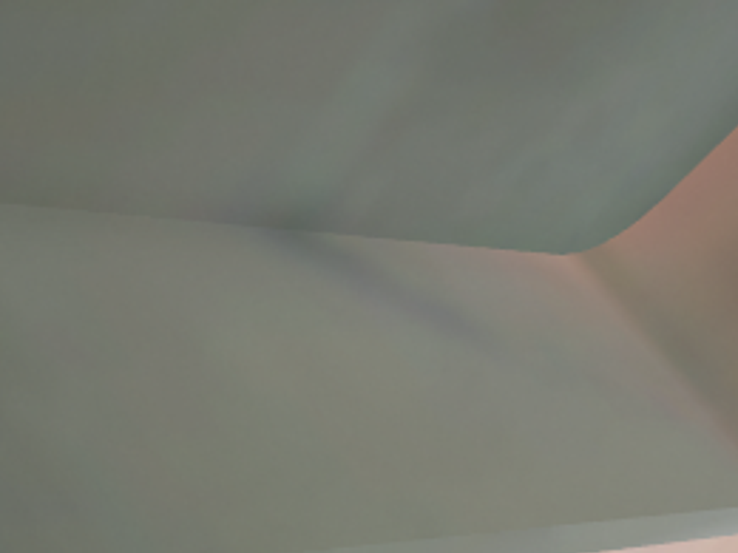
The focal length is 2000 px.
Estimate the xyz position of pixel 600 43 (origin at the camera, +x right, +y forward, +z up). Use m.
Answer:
(0.019, 0.164, 0.019)

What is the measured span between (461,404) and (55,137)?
0.04m

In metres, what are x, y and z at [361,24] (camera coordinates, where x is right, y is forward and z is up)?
(-0.001, 0.143, 0.018)

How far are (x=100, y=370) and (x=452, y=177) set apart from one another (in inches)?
1.90

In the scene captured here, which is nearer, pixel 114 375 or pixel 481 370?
pixel 114 375

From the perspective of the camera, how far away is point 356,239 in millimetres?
163

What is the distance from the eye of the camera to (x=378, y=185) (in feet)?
0.53

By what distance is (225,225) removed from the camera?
5.95 inches

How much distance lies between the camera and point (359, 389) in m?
0.14

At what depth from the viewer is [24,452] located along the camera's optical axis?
0.12 meters

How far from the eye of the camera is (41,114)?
0.13 meters

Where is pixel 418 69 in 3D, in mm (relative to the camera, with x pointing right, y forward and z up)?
(4, 151, 16)

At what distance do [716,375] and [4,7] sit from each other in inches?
3.41

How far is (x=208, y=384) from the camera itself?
13.2cm

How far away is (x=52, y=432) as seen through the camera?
0.387 ft

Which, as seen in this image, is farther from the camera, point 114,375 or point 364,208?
point 364,208

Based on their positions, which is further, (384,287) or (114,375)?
(384,287)

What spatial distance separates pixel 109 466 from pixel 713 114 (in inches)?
3.40

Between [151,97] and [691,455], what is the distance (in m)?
0.06

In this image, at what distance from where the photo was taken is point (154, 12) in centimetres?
12.9

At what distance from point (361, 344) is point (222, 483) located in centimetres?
2.8
